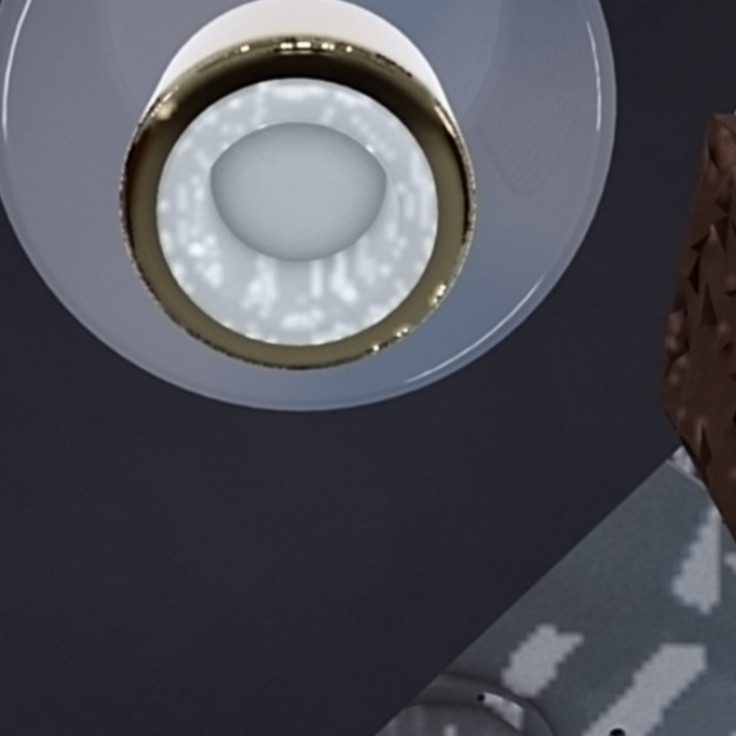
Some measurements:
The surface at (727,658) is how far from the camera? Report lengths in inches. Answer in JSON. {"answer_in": 32.4}
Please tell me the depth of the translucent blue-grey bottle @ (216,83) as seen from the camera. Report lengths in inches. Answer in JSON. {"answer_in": 3.4}
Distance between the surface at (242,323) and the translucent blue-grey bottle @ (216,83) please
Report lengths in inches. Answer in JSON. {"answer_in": 0.8}
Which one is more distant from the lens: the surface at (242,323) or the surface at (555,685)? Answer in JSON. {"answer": "surface at (555,685)"}
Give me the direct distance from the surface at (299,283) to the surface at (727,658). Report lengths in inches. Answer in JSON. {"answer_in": 31.7}
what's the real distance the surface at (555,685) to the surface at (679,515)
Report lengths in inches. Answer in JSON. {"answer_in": 6.9}
